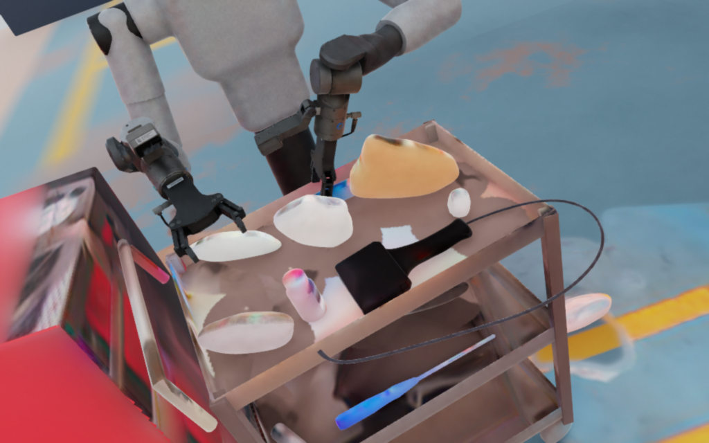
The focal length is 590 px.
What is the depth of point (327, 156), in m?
1.13
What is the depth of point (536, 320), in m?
1.26
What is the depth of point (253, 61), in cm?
124.8
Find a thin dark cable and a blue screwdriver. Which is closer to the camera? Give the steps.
Thin dark cable: at (379, 356), depth ≈ 79.2 cm
Blue screwdriver: at (350, 419), depth ≈ 117.7 cm
Depths: 79.2 < 117.7
Answer: thin dark cable
